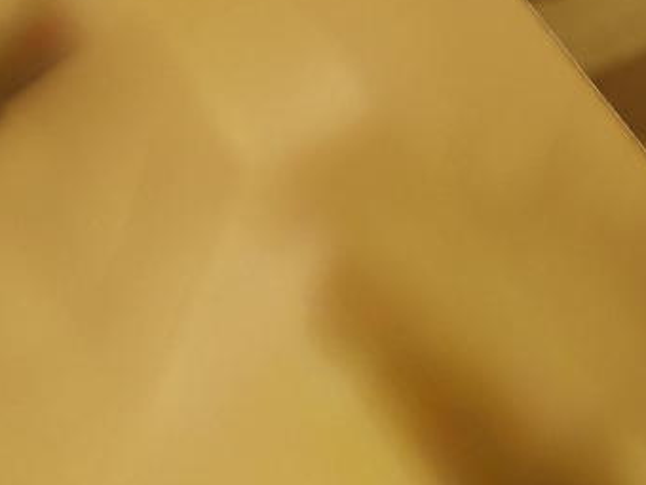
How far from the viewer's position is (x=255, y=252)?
3.057ft

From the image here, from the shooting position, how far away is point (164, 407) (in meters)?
0.93

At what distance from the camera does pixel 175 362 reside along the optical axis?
927mm

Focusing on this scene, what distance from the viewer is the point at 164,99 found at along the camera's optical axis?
3.073ft

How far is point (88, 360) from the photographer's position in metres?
0.93

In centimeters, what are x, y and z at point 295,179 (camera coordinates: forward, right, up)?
(93.5, -0.5, 1.1)

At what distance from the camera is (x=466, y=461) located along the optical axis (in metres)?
0.93

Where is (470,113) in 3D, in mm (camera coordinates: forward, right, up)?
(939, 26, 23)

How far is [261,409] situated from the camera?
0.93 meters

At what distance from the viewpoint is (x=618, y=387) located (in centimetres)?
93.0

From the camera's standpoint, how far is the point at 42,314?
0.93 meters

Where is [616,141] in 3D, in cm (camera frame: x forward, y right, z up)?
(93.9, 5.2, 1.8)
